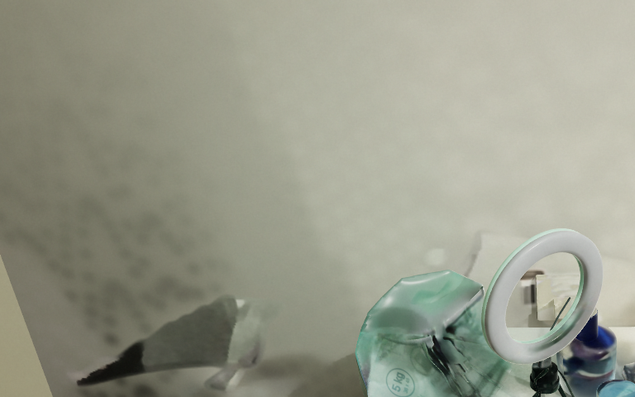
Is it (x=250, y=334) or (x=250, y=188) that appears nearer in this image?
(x=250, y=188)

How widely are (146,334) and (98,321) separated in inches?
3.61

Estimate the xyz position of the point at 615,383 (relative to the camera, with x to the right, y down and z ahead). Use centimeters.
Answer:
(37.0, 23.0, 101.0)

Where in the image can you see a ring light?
[584, 307]

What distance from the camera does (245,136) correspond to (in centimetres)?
123.1

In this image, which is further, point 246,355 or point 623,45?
point 246,355

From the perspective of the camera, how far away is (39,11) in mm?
1205

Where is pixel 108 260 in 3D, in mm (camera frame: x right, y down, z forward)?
(-359, 107, 1397)

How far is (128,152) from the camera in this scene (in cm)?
128.7

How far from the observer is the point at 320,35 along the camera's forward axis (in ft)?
3.718

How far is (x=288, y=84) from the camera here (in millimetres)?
1177

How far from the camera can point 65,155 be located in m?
1.315

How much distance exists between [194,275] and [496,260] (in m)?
0.500

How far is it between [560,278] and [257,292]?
0.487 m

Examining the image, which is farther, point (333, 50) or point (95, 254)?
point (95, 254)

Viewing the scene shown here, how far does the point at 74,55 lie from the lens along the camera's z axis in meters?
1.227

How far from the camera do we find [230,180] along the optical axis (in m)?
1.272

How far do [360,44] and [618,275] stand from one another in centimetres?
51.6
